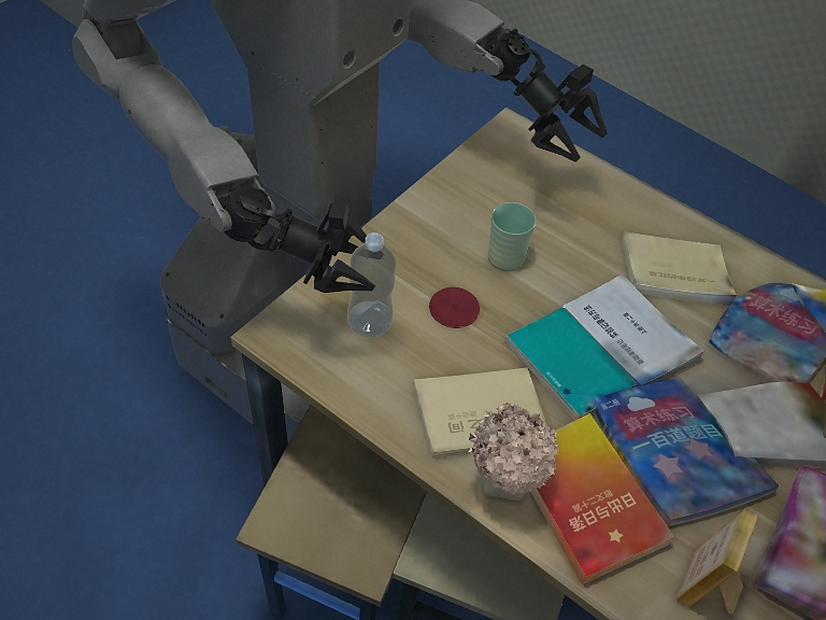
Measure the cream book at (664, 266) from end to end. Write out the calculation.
Real size ≈ 18.8 cm
Opposite edges: (626, 261), (729, 276)
Size in pixels = √((729 - 626)² + (276 - 261)²) = 104 px
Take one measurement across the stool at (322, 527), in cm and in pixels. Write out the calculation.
Real size ≈ 28.3 cm
Opposite edges: (261, 493), (394, 567)
Size in pixels = √((394 - 261)² + (567 - 493)²) = 152 px
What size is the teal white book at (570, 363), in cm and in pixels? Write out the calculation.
Real size ≈ 17.8 cm
Opposite edges: (533, 322), (601, 397)
Size in pixels = √((601 - 533)² + (397 - 322)²) = 101 px
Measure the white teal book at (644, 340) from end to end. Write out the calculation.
Real size ≈ 20.8 cm
Opposite edges: (595, 288), (675, 373)
Size in pixels = √((675 - 595)² + (373 - 288)²) = 117 px
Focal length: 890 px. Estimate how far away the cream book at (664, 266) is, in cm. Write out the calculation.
Depth = focal length × real size / size in pixels = 890 × 18.8 / 104 = 160.9 cm
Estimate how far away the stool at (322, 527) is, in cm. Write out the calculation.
Depth = focal length × real size / size in pixels = 890 × 28.3 / 152 = 165.7 cm
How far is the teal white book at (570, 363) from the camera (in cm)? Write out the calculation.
Depth = focal length × real size / size in pixels = 890 × 17.8 / 101 = 156.9 cm
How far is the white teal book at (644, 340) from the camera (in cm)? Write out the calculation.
Depth = focal length × real size / size in pixels = 890 × 20.8 / 117 = 158.2 cm
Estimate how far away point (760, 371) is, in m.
1.507
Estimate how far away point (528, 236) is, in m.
1.567
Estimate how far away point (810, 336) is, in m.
1.553
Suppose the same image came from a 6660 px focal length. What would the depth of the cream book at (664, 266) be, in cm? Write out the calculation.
Depth = focal length × real size / size in pixels = 6660 × 18.8 / 104 = 1203.9 cm
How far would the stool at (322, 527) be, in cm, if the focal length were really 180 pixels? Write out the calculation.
Depth = focal length × real size / size in pixels = 180 × 28.3 / 152 = 33.5 cm
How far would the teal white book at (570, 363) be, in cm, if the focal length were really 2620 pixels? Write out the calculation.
Depth = focal length × real size / size in pixels = 2620 × 17.8 / 101 = 461.7 cm
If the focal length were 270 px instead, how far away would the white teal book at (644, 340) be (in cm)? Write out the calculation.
Depth = focal length × real size / size in pixels = 270 × 20.8 / 117 = 48.0 cm
